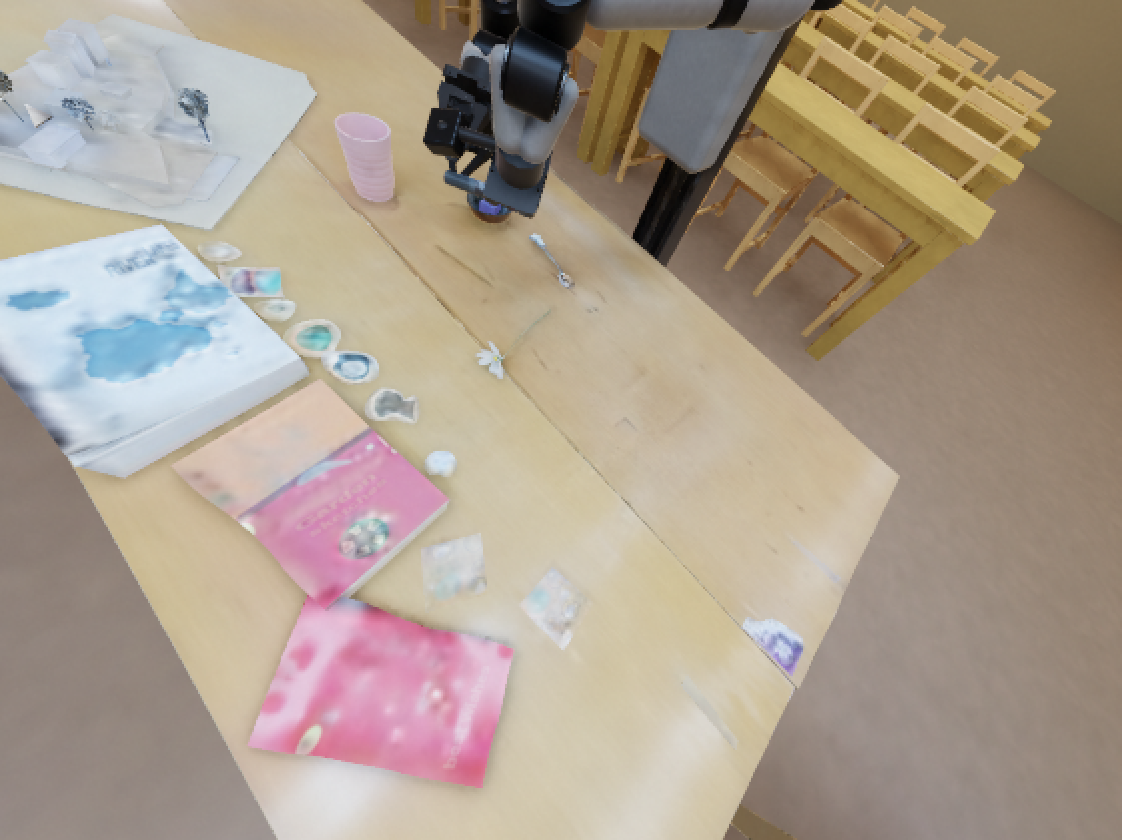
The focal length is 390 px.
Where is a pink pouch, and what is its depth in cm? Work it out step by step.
Pixel: (400, 709)
Edge pixels: (277, 666), (499, 720)
Apparent span = sqrt((499 - 277)^2 + (720 - 666)^2) = 228 px
True span ≈ 20.6 cm
Distance from the camera = focal length * true span / apparent span = 390 * 20.6 / 228 = 35.2 cm
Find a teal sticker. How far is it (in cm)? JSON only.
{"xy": [326, 334], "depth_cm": 53.3}
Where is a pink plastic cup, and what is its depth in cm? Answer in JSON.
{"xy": [352, 130], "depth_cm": 63.4}
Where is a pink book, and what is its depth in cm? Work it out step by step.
Pixel: (316, 457)
Edge pixels: (245, 423), (391, 559)
Apparent span = sqrt((391 - 245)^2 + (559 - 423)^2) = 200 px
True span ≈ 22.6 cm
Distance from the camera = focal length * true span / apparent span = 390 * 22.6 / 200 = 44.1 cm
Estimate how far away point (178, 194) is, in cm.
57.2
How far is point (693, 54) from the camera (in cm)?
68.3
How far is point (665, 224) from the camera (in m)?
1.003
